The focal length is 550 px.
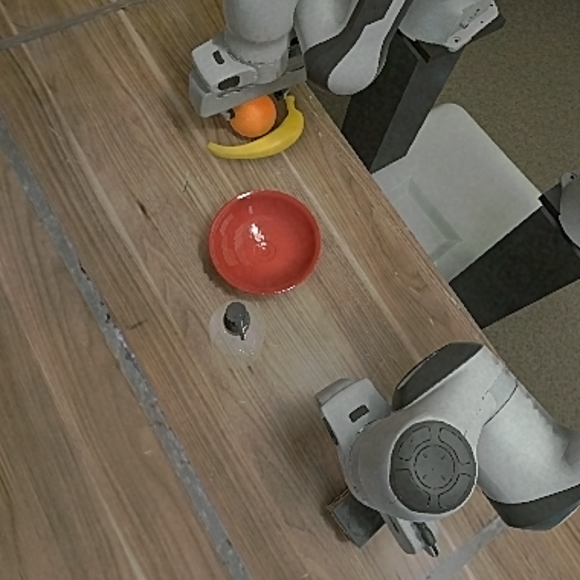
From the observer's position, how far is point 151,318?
817mm

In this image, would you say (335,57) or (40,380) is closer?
(335,57)

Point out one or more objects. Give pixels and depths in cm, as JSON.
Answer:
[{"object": "dispenser bottle", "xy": [237, 341], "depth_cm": 66.7}, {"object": "banana", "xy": [258, 147], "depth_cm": 87.2}, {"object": "red dish", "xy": [260, 249], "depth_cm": 85.1}]

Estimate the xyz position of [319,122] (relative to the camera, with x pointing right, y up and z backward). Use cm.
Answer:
(5.3, 29.5, -92.4)

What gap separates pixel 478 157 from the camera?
150.5 centimetres

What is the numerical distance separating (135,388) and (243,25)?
499mm

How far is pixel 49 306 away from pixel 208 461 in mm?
310

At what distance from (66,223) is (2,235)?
0.087 meters

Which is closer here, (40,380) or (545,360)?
(40,380)

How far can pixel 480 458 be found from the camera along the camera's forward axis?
0.502 m

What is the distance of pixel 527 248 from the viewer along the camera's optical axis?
39.65 inches

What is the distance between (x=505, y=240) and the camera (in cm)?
105.4

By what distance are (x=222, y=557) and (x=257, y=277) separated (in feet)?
1.187

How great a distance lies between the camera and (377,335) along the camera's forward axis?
833 mm

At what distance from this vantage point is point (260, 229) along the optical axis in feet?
2.802

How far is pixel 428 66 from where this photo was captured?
1031 mm

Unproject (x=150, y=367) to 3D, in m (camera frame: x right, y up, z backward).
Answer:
(-0.189, -0.101, -0.799)

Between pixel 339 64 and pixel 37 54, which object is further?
pixel 37 54
